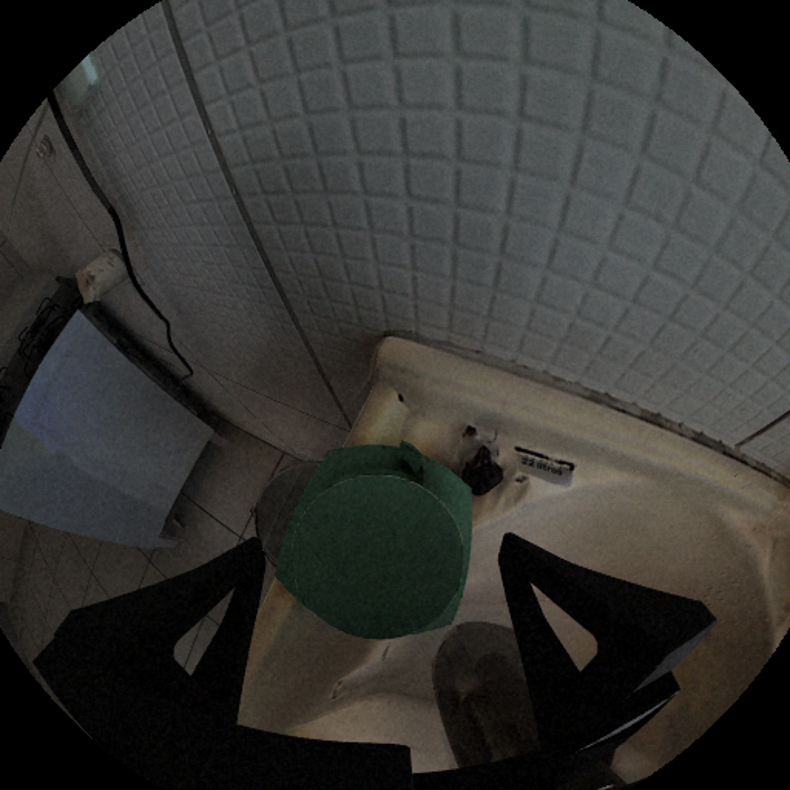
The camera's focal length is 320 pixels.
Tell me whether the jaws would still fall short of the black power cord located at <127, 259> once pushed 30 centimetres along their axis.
No.
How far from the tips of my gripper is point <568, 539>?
About 25.0 centimetres.
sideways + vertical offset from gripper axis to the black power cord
25.2 centimetres to the left, 15.3 centimetres up.
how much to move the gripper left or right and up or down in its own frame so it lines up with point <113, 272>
33.2 centimetres to the left, 15.8 centimetres up.
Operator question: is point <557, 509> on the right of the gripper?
Yes.
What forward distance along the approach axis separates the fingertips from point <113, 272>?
About 21.9 centimetres.
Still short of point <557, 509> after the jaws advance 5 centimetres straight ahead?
Yes.
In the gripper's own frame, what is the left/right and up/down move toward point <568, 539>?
18.2 centimetres to the right, 12.5 centimetres down.
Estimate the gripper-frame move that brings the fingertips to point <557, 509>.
12.9 centimetres to the right, 5.3 centimetres down, 8.1 centimetres forward.
